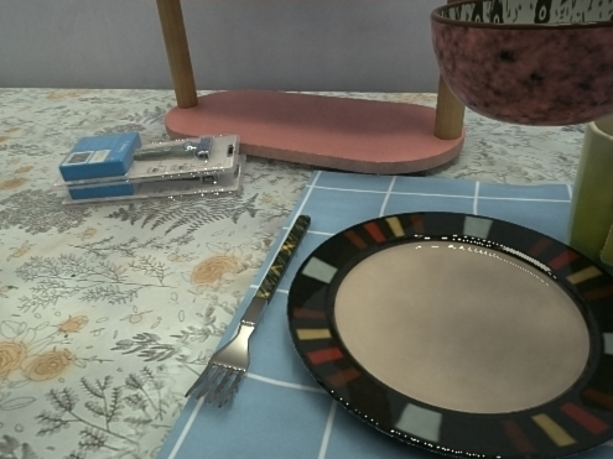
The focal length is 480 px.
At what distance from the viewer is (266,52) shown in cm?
79.0

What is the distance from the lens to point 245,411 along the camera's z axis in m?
0.278

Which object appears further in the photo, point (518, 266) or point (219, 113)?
point (219, 113)

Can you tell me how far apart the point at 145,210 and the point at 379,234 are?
24.7cm

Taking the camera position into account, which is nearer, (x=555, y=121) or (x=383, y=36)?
(x=555, y=121)

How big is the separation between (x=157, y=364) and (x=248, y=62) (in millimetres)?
613

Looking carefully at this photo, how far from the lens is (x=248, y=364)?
0.994 feet

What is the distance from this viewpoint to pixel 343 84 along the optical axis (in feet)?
2.592

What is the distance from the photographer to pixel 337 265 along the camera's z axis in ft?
1.200

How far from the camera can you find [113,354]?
328mm

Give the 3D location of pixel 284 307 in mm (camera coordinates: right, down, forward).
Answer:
(-17, 57, 351)

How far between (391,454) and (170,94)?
718 mm

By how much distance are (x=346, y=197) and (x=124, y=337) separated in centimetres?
24.7

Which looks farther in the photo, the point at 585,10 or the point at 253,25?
the point at 253,25

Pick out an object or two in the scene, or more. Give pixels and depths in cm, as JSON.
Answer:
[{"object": "packaged shaving razor", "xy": [170, 161], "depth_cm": 52.1}, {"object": "beige plate", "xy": [567, 366], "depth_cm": 28.8}, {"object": "dark handled utensil", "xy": [238, 349], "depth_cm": 31.3}, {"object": "pink shelf", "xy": [286, 134], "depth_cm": 57.8}]

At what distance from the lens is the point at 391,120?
1.949 feet

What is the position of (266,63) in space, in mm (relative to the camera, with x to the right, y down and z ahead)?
(-66, -274, 801)

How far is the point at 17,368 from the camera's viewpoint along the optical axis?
32.1 cm
